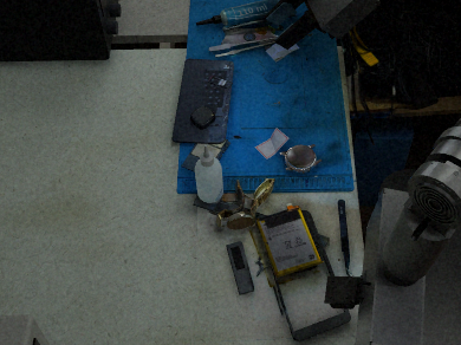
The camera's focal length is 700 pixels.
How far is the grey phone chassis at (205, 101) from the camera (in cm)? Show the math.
True size ≈ 7.7 cm
Opposite edges: (178, 98), (229, 105)
Size in the image = √((229 - 178)² + (105 - 98)²) = 51 px
Distance = focal length · true size / size in the image = 700 · 7.7 / 51 = 105.7 cm
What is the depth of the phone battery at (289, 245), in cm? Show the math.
True size ≈ 8.5 cm
Opposite edges: (275, 212), (300, 270)
Size in the image = √((300 - 275)² + (270 - 212)²) = 63 px
Distance = focal length · true size / size in the image = 700 · 8.5 / 63 = 94.4 cm
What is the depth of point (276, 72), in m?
1.096
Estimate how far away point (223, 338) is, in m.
0.821
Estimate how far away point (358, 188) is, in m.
1.900
